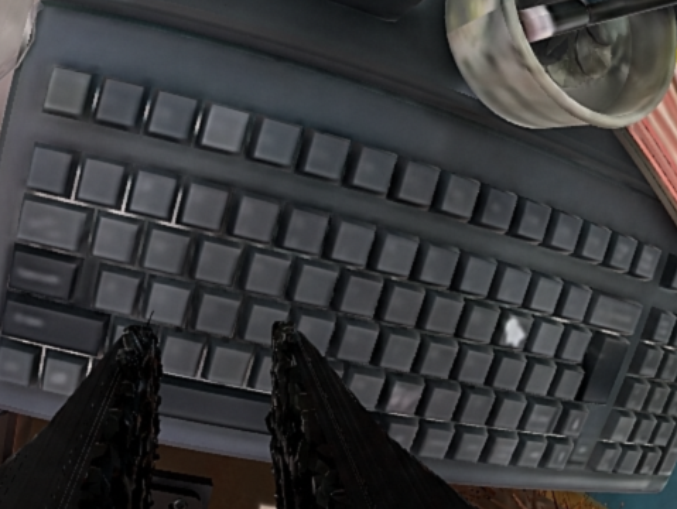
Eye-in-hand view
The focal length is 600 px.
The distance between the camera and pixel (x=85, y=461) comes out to 53 mm.
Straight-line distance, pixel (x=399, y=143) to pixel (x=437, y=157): 17 mm.
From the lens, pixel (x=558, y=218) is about 251 mm away.
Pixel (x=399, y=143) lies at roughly 230 mm from the camera.
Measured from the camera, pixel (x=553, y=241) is 252 mm away.
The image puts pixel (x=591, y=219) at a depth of 264 mm.
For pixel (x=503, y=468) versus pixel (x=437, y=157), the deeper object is pixel (x=503, y=468).
